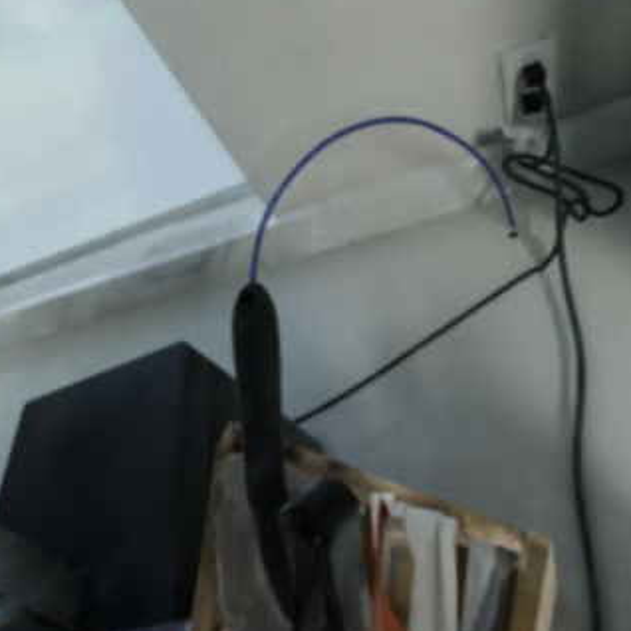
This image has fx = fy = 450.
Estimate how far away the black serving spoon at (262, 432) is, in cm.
22.6
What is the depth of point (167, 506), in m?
0.337
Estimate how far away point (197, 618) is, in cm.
25.3
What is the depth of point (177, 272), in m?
0.922
